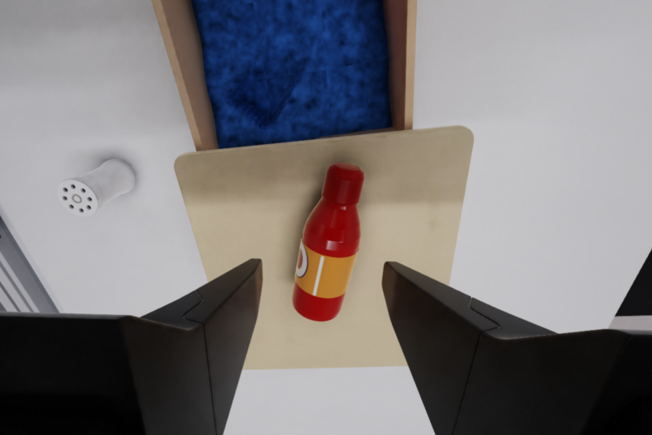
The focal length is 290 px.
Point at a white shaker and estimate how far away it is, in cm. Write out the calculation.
Location: (97, 187)
Edges: (90, 171), (104, 204)
Apparent span = √((104 − 90)² + (204 − 171)²) = 36 px
True span ≈ 2.7 cm
Depth = focal length × true span / apparent span = 290 × 2.7 / 36 = 21.8 cm
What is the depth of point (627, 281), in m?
0.284
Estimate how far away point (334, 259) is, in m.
0.133
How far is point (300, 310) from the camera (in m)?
0.154
